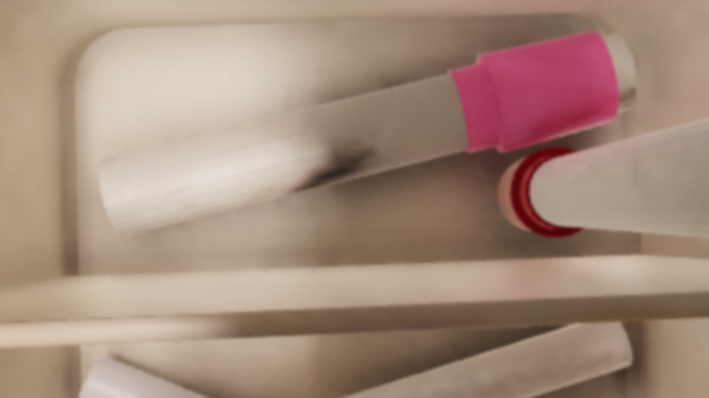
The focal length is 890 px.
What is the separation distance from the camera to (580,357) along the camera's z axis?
162 millimetres

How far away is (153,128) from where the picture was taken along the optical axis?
17.1cm

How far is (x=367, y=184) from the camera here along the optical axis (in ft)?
0.564

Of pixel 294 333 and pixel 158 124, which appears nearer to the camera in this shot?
pixel 294 333

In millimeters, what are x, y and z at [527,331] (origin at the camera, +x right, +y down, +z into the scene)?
(34, 26, 172)

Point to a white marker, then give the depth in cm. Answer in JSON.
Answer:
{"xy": [693, 177], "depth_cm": 7.8}

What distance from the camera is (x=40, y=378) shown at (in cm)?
15.6

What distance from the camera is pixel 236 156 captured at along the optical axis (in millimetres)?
156

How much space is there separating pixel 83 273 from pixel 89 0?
0.053m

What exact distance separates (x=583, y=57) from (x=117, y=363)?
102mm

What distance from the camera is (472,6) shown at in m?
0.165

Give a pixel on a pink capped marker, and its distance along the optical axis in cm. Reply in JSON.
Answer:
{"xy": [301, 143], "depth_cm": 15.6}

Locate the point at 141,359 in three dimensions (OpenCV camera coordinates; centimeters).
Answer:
(-4.1, 3.1, 17.1)

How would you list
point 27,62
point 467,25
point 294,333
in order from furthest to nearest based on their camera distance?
point 467,25, point 27,62, point 294,333

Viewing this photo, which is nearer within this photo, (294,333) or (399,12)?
(294,333)

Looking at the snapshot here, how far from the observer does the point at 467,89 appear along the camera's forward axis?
0.157 metres

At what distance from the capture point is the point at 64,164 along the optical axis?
16.9 centimetres

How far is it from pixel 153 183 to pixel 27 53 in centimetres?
3.1
